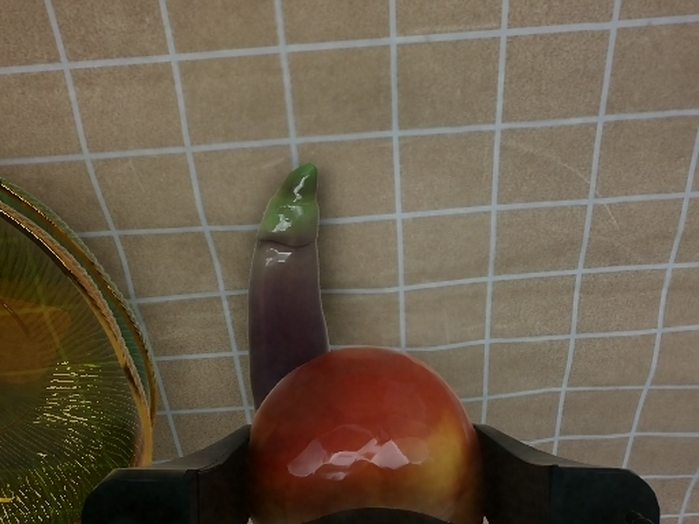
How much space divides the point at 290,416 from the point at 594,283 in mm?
186

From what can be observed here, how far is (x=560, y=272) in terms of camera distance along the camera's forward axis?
241 millimetres

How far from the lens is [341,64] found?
0.656 ft

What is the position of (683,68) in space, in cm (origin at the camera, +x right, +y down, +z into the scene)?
(14.8, -8.6, 20.3)

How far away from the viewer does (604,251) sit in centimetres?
23.7

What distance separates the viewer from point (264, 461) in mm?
136

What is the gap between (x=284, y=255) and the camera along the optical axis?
0.672 feet

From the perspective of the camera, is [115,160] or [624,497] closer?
[624,497]

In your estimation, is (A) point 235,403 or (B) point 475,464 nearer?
(B) point 475,464

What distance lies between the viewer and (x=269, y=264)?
20.6cm

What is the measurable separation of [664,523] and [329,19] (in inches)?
15.21

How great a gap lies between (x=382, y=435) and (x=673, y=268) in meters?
0.201

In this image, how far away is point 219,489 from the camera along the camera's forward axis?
12.0 centimetres

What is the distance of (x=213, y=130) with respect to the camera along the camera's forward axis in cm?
20.8

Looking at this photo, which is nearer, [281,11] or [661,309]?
[281,11]

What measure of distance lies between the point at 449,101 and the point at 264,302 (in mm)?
124

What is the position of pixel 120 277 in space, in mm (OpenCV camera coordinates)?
(-120, 8, 240)
